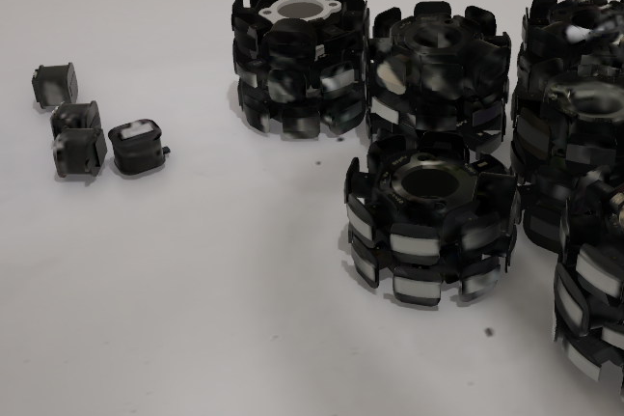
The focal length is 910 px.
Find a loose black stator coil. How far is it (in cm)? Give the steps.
Location: (135, 138)
Opposite edges: (130, 122), (146, 170)
Span in pixels = √((146 − 130)² + (170 − 122)²) = 51 px
Physical span ≈ 3.1 cm
Depth = focal length × physical span / span in pixels = 910 × 3.1 / 51 = 55.3 cm
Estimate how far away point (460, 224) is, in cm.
42.8
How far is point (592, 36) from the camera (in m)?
0.523
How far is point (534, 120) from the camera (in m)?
0.448
